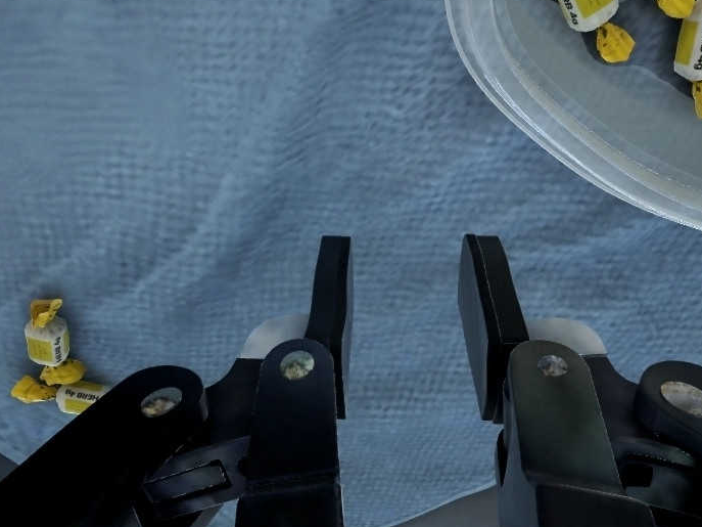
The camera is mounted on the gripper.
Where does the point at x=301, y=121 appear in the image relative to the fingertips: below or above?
Above.
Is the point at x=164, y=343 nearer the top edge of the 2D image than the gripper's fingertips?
No.
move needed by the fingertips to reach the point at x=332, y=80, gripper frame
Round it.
Left: 0.02 meters; up: 0.02 meters; forward: 0.08 meters.
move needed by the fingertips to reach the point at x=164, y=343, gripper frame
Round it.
Left: 0.11 meters; down: 0.10 meters; forward: 0.08 meters.
